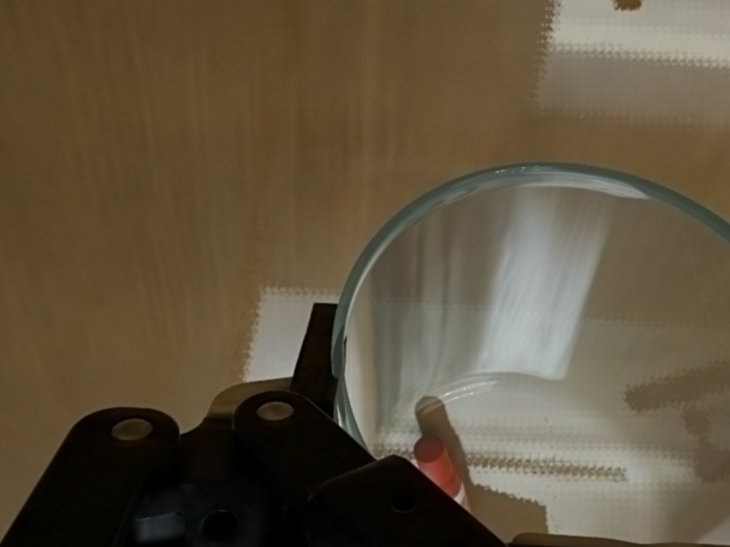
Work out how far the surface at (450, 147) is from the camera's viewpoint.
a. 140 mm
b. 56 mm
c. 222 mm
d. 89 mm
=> c
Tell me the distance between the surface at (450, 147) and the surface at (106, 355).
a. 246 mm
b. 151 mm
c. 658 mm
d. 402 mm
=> b
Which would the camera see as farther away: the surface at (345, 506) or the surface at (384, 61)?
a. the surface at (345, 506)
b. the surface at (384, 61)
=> b
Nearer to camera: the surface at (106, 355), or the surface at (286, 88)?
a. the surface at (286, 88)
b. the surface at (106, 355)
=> a
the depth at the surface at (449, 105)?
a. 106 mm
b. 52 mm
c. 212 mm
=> c
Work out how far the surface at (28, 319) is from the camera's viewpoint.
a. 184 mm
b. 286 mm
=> b
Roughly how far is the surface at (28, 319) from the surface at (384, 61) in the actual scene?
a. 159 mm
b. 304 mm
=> a
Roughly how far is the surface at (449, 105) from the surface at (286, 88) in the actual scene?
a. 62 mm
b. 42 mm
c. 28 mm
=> b
